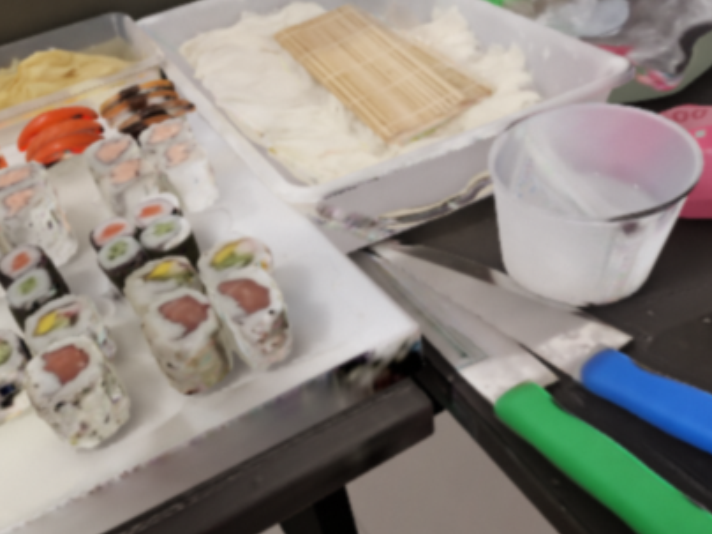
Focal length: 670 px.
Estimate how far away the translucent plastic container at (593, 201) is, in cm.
47.0
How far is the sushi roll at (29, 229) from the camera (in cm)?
42.5
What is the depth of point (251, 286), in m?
0.359
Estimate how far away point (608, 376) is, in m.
0.380
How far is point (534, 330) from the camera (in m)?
0.428
